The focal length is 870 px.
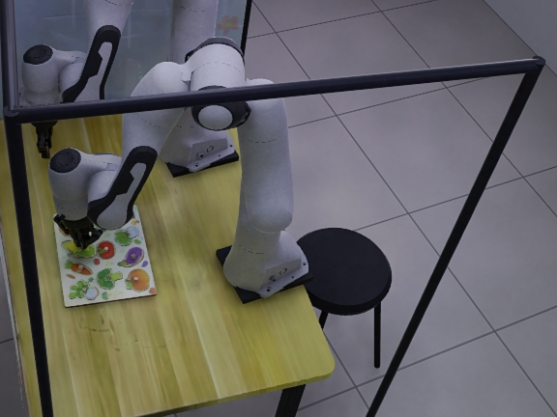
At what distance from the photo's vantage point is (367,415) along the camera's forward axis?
2213 mm

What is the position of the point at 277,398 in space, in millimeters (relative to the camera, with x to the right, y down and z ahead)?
(-5, 628, 2873)

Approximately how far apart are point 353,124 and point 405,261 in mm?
755

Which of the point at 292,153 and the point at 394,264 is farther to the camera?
the point at 292,153

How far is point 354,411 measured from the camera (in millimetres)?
2881

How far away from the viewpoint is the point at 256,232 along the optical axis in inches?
81.16

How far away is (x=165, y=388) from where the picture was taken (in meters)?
2.02

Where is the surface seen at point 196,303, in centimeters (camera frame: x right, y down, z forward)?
(-20.5, 23.9, 218.3)

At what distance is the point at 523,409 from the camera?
2.98 meters

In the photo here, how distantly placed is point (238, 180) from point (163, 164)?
0.712 feet

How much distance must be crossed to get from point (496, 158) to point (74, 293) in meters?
1.13

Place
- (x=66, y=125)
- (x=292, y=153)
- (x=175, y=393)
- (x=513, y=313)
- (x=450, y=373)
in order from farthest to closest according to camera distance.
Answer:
1. (x=292, y=153)
2. (x=513, y=313)
3. (x=450, y=373)
4. (x=66, y=125)
5. (x=175, y=393)

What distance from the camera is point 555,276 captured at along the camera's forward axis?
339.2 cm

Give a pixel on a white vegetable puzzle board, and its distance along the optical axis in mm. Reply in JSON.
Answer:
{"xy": [107, 296], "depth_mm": 2150}

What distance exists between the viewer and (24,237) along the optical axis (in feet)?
4.23

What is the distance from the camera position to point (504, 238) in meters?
3.48

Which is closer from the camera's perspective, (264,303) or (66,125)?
(264,303)

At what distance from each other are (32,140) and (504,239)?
1.92m
